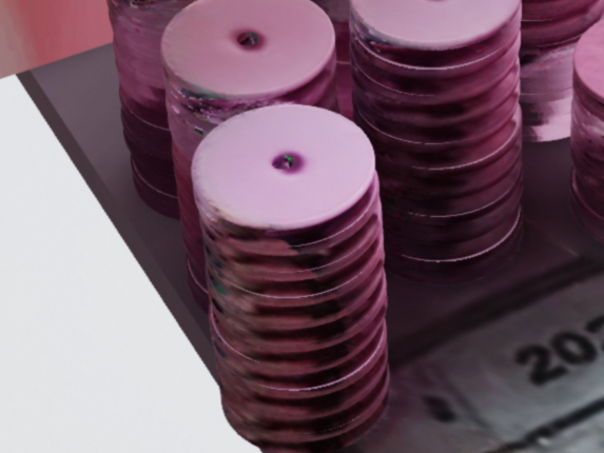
Could you tell me how far apart the pink disc at pixel column 277, row 27 and point column 190, row 160 really are?
Answer:
It comes to 8 cm.
In this image, which is closer: point column 350, row 148 or point column 524, row 96?
Answer:
Looks like point column 350, row 148.
I want to know how far point column 363, row 309 is from the camera.
Answer:
Around 125 cm.
Length of the straight line joining point column 292, row 274 and point column 289, row 104?
Answer:
Looks like 9 cm.
